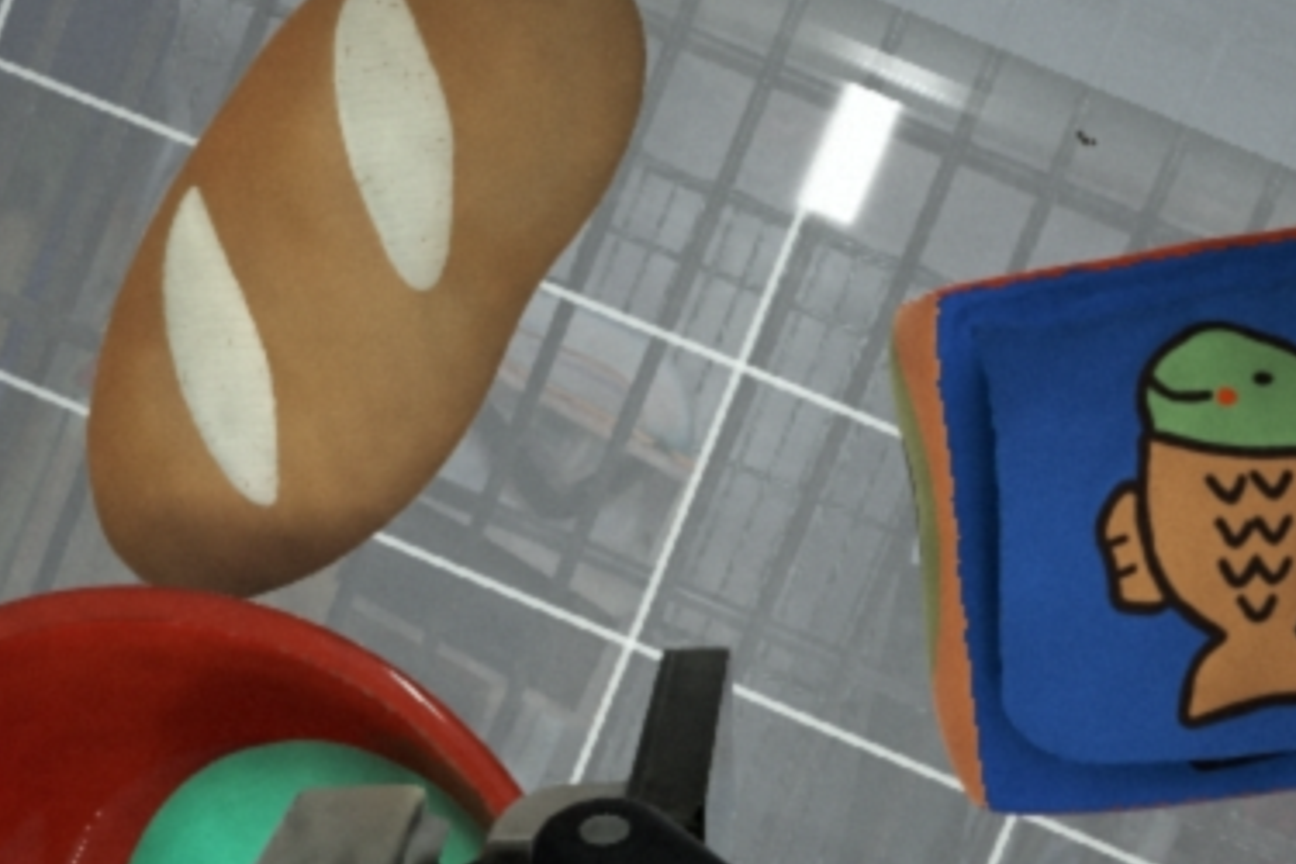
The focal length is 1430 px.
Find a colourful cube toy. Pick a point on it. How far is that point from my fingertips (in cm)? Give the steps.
Where the fingertips would meet: at (1076, 686), depth ≈ 17.0 cm
Colourful cube toy: at (1214, 537), depth ≈ 18.8 cm
Forward = object depth - fingertip depth = 18.8 - 17.0 = 1.8 cm
Right of the fingertips ≈ 2.2 cm
Down from the fingertips ≈ -1.7 cm
Straight-line distance = √(forward² + right² + down²) = √(1.8² + 2.2² + (-1.7)²) = 3.3 cm
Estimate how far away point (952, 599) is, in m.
0.206
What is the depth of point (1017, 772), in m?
0.204
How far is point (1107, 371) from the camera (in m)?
0.192
